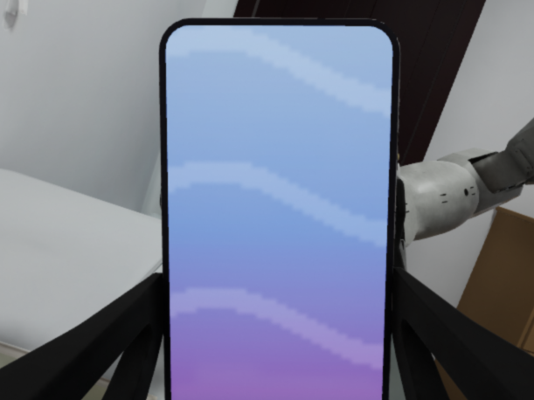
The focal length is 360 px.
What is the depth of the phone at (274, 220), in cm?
10.5
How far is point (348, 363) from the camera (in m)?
0.108
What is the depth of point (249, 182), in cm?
10.4
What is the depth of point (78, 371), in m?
0.068
